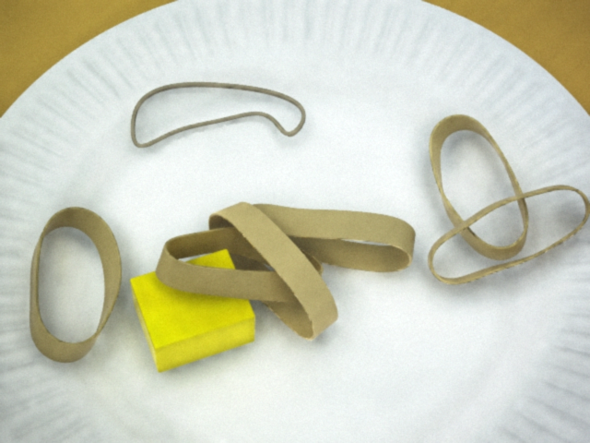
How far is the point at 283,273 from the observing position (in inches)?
13.31

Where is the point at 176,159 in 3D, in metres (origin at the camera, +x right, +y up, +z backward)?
(-0.042, 0.022, -0.394)

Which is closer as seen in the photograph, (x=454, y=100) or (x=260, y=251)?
(x=260, y=251)

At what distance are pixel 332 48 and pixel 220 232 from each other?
94 mm

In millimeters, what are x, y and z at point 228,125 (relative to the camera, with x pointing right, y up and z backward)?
(-24, 34, -403)

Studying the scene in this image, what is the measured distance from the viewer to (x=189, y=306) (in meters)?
0.341

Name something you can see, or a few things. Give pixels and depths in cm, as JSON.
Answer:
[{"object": "yellow block", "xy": [171, 317], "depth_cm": 33.9}, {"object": "thin rubber band", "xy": [298, 104], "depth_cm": 40.5}, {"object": "thick rubber band", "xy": [86, 225], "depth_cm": 36.9}]

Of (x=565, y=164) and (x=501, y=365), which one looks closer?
(x=501, y=365)

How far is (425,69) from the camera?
40.6 cm

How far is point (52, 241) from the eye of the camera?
1.198 ft

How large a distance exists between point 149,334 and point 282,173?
0.281ft

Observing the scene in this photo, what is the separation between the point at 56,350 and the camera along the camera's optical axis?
1.095 feet

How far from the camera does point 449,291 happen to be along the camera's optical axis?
36.9 cm

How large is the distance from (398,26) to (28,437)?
0.651 feet

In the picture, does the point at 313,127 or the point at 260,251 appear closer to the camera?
the point at 260,251

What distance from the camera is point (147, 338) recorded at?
34.9 cm

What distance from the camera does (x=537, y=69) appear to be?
39.8 centimetres

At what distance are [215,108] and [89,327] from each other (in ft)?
0.319
